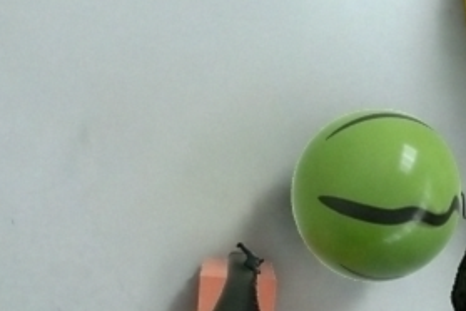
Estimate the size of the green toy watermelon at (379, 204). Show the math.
True size ≈ 7.0 cm
Opposite edges: (348, 113), (405, 277)
Apparent size = √((405 − 348)² + (277 − 113)²) = 174 px
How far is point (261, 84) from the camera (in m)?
0.226
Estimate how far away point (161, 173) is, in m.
0.230
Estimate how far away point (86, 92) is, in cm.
22.8
